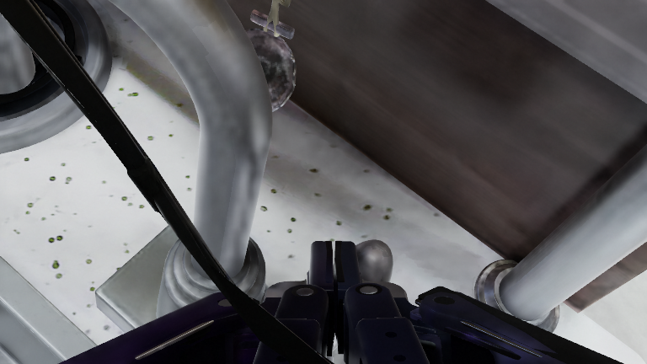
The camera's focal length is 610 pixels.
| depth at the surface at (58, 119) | 31.6 cm |
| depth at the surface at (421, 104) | 29.9 cm |
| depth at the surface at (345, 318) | 15.7 cm |
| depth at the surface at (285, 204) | 32.5 cm |
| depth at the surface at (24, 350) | 29.5 cm |
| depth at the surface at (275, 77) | 27.2 cm |
